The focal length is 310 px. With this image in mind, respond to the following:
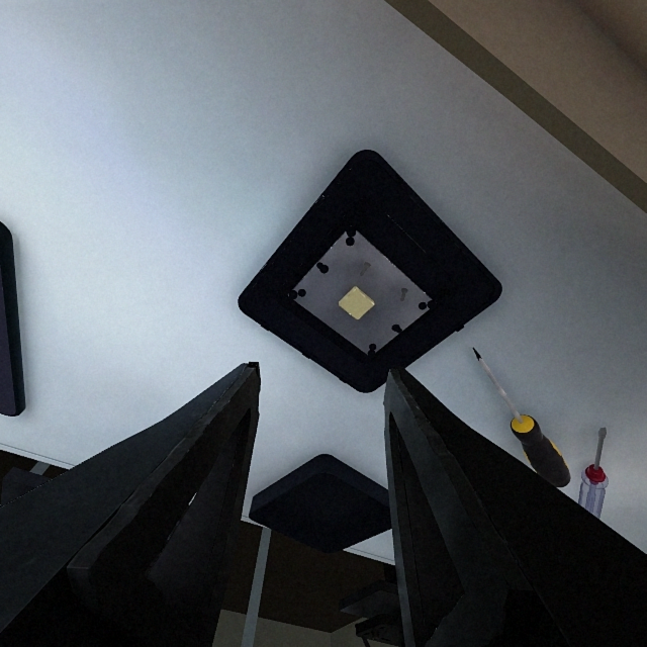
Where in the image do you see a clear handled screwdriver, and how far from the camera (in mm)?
(586, 495), 266 mm

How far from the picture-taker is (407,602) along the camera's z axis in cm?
6.7

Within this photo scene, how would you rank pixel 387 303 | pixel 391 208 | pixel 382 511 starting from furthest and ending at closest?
pixel 382 511 > pixel 387 303 > pixel 391 208

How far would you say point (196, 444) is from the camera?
0.178ft

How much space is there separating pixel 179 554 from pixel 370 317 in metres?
0.14

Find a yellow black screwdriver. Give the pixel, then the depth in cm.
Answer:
[556, 466], 22.8 cm

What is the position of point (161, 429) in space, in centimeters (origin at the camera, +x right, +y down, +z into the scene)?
(-3.0, 2.0, 5.8)

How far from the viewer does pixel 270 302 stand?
182mm

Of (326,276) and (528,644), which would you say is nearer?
(528,644)

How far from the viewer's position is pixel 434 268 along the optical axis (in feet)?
0.56

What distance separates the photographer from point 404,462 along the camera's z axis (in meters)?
0.08

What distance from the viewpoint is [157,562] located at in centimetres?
7.1

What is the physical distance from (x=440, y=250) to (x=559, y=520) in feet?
0.46

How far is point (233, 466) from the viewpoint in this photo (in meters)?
0.08

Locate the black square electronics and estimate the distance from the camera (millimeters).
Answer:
[382, 208], 152 millimeters

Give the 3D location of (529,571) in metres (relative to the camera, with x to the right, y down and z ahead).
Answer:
(0.022, 0.026, 0.033)

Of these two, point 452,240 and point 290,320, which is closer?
point 452,240

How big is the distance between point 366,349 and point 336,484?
0.16m

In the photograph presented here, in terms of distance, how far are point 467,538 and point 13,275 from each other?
24.8 cm

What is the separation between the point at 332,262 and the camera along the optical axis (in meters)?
0.17
